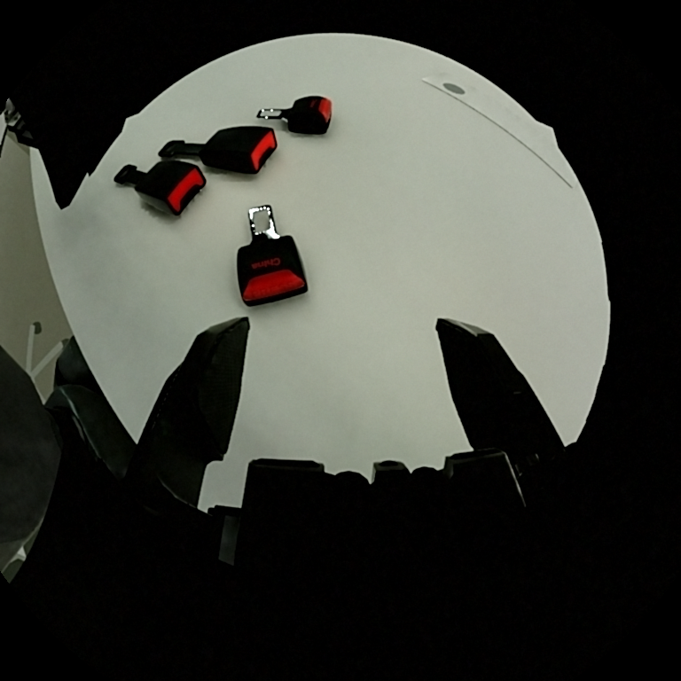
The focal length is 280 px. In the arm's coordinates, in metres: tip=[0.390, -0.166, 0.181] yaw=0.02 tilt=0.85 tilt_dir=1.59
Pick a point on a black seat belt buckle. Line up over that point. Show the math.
Black seat belt buckle: pixel (182, 181)
Going straight down, the gripper lands at: (336, 359)
Offset right in the picture ≈ -0.148 m
Offset up in the picture ≈ 0.161 m
Picture right, in the arm's axes = (cos(yaw), sin(yaw)) = (cos(0.02), sin(0.02)) = (1.000, 0.020)
Picture up, in the arm's axes = (-sin(yaw), cos(yaw)) = (-0.020, 1.000)
Move = offset right × picture right + offset up × picture up = -0.148 × (1.000, 0.020) + 0.161 × (-0.020, 1.000) = (-0.151, 0.158) m
Target = tip + move = (0.390, -0.166) + (-0.151, 0.158) = (0.239, -0.008) m
Distance to move = √((-0.151)² + 0.158²) = 0.219 m
Lined up before moving (within 0.02 m)? 0.219 ≥ 0.02, so no
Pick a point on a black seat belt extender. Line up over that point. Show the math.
Black seat belt extender: pixel (260, 275)
Going straight down, the gripper lands at: (336, 359)
Offset right in the picture ≈ -0.056 m
Offset up in the picture ≈ 0.055 m
Picture right, in the arm's axes = (cos(yaw), sin(yaw)) = (cos(0.02), sin(0.02)) = (1.000, 0.020)
Picture up, in the arm's axes = (-sin(yaw), cos(yaw)) = (-0.020, 1.000)
Move = offset right × picture right + offset up × picture up = -0.056 × (1.000, 0.020) + 0.055 × (-0.020, 1.000) = (-0.057, 0.054) m
Target = tip + move = (0.390, -0.166) + (-0.057, 0.054) = (0.333, -0.112) m
Distance to move = √((-0.057)² + 0.054²) = 0.079 m
Lined up before moving (within 0.02 m)? 0.079 ≥ 0.02, so no
